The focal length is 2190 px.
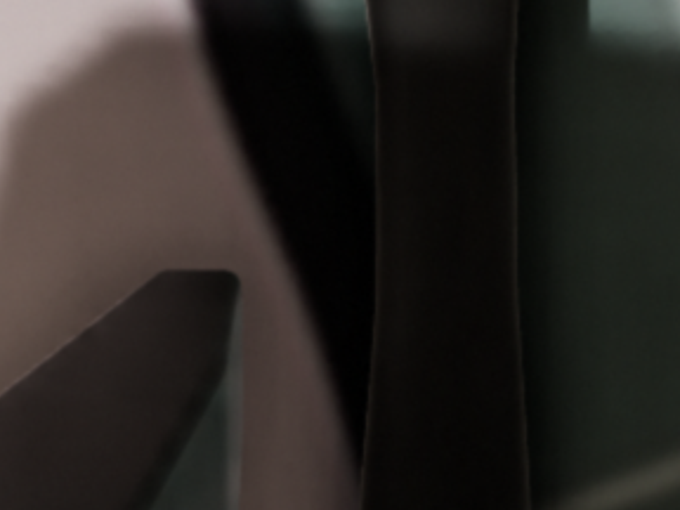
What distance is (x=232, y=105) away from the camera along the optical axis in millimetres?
134

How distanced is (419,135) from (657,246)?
1.9 cm

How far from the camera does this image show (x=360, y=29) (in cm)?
13.3

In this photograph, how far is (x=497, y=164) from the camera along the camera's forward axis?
0.124m

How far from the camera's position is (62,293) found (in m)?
0.134

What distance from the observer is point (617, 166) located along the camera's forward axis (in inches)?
5.26

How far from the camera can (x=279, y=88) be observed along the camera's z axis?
0.134m

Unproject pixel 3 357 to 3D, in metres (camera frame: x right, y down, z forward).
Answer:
(-0.021, 0.006, 0.134)

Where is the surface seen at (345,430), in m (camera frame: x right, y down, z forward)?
(0.000, 0.011, 0.134)

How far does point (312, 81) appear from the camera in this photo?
134 mm

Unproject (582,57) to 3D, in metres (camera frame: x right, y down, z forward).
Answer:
(0.015, -0.012, 0.133)

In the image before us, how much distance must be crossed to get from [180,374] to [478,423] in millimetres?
34

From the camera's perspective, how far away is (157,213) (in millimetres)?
134

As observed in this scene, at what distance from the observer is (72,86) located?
0.438 feet

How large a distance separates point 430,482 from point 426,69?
23 millimetres

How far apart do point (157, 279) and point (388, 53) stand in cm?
2.5
